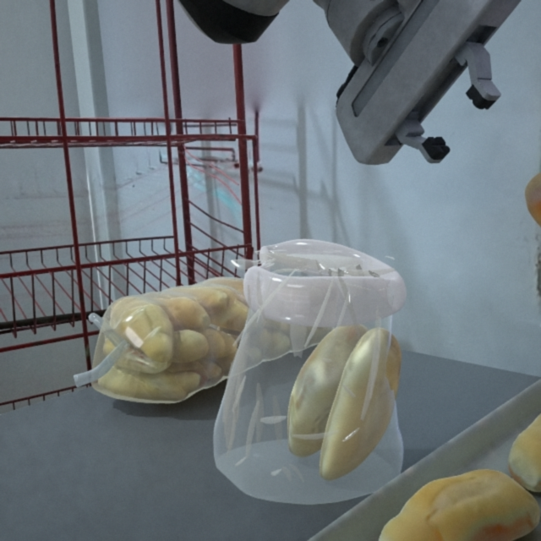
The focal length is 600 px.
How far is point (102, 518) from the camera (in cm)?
52.5
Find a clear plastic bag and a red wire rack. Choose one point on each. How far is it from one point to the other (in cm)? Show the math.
Clear plastic bag: pixel (320, 363), depth ~ 50.0 cm
Red wire rack: pixel (237, 67), depth ~ 108.5 cm
Difference in the image plane ~ 45.7 cm
Depth difference = 108.5 - 50.0 = 58.5 cm
Straight-line distance = sqrt(difference in the image plane**2 + depth difference**2) = sqrt(45.7**2 + 58.5**2) = 74.2 cm
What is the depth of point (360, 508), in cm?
46.8
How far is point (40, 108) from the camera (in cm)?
158.9
